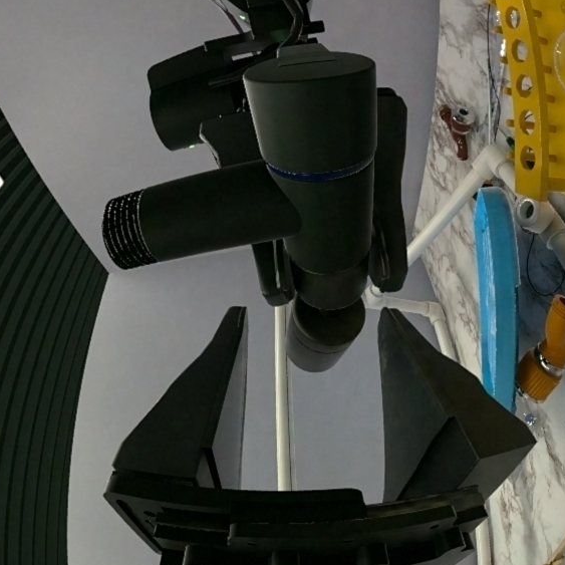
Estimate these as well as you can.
How far should the end effector advance along its axis to be level with the orange faucet at pixel (537, 383)? 8 mm
Estimate the straight-line distance from the gripper tips to point (537, 158). 240 mm
How far do the fingertips need to slide left or right to match up with the orange faucet at pixel (537, 383)? right by 168 mm
Point (557, 137): how do the jaws need to move on all three axes to get there? right by 271 mm; up by 127 mm; forward by 150 mm
how far forward must the claw go to be level with point (489, 78) 288 mm
